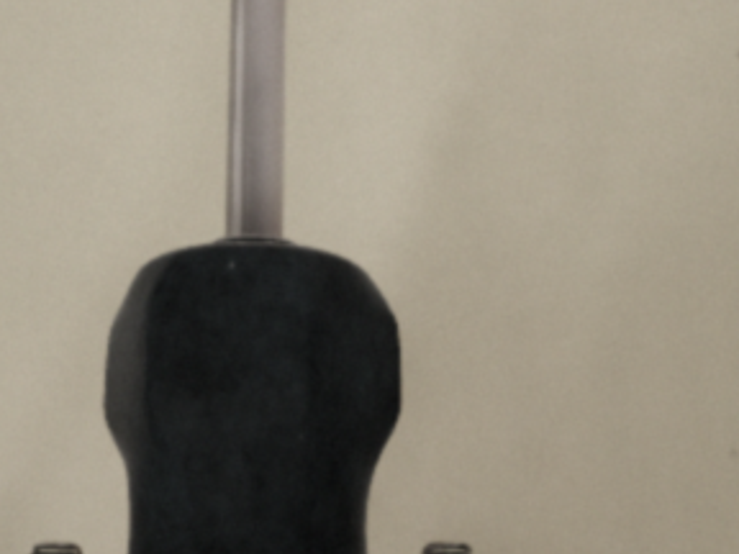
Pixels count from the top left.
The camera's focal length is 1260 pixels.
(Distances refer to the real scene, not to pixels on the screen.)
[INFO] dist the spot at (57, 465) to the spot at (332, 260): 9 centimeters
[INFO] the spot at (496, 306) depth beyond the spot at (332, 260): 8 centimeters
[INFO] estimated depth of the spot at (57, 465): 17 centimeters
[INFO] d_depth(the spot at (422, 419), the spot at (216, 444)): 8 centimeters
